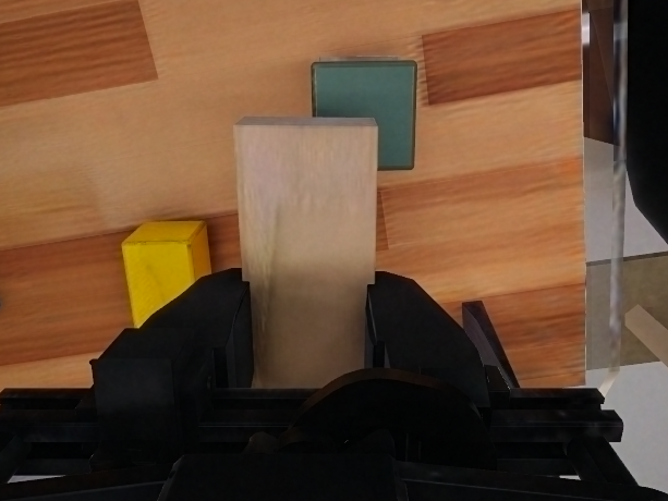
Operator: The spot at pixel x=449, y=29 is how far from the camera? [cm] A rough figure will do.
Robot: 22
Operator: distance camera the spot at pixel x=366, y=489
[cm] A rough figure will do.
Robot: 6
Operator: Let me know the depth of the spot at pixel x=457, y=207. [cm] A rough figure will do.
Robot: 25
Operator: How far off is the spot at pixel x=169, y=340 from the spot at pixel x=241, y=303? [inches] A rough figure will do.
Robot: 1
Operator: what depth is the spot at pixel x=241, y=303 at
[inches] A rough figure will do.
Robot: 4
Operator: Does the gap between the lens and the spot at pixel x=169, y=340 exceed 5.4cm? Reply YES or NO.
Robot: YES
